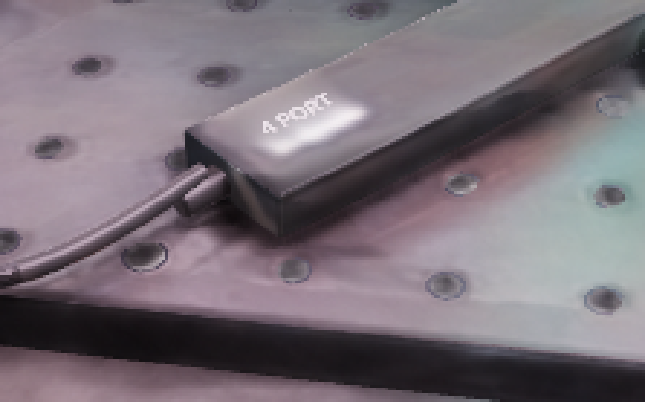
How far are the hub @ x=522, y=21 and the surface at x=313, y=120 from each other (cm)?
4.8
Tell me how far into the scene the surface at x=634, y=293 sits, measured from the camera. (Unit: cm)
23.8
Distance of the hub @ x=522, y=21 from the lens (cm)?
27.7
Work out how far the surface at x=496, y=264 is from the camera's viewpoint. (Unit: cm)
24.4
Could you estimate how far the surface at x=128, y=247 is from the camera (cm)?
25.0
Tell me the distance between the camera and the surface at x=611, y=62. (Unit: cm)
28.1
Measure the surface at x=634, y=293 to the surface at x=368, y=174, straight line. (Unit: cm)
4.9
